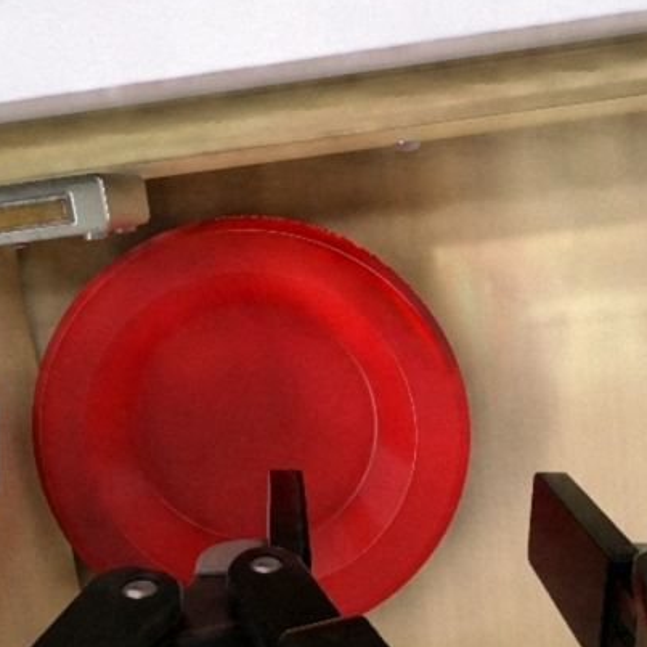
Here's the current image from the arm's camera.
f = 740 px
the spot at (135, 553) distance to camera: 232 millimeters
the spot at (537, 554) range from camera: 161 millimeters
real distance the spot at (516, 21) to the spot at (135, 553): 185 millimeters
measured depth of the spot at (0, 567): 210 millimeters
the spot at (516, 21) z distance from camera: 128 millimeters
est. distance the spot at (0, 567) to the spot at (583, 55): 198 millimeters
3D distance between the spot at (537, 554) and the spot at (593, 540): 30 millimeters
